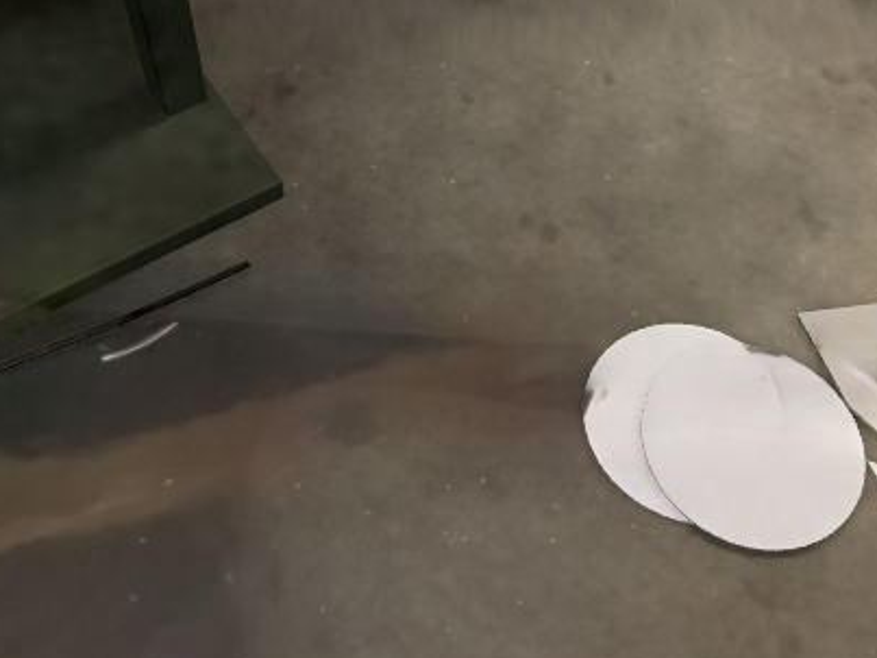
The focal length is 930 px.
Width of the white disk at (758, 441) greater than 14 centimeters? Answer in JSON. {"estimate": true}
What's the z-distance of the white disk at (758, 441) from the camera in cm? Answer in JSON. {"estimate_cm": 86.2}
